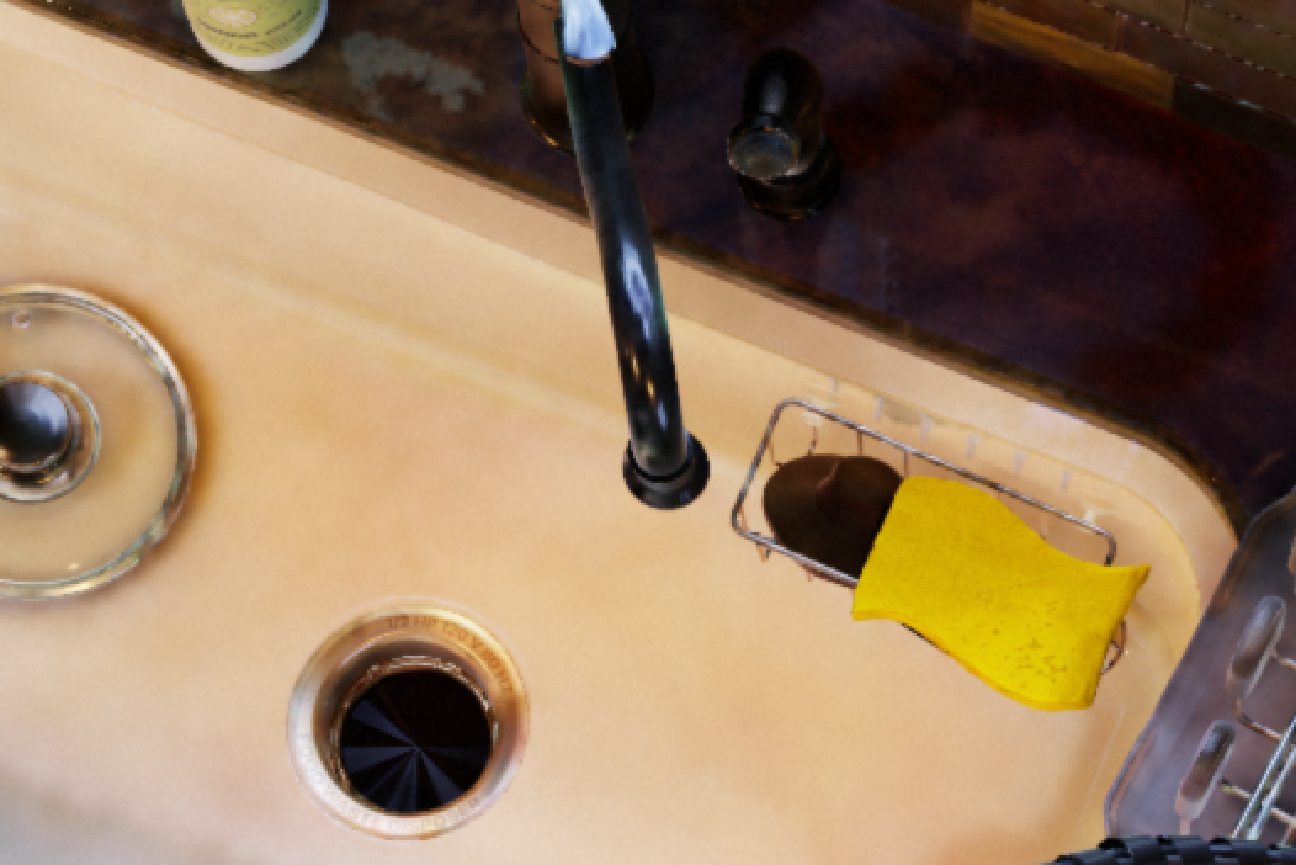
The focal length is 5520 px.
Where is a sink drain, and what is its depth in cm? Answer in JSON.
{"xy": [439, 760], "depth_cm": 268.9}
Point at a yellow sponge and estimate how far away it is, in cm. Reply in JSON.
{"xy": [964, 538], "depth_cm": 248.9}
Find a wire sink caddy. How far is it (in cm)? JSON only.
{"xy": [821, 568], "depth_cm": 250.6}
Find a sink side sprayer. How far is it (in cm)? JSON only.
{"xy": [787, 176], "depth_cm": 244.0}
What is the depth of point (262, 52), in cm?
245.9
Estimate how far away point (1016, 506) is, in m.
2.575
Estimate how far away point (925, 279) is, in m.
2.463
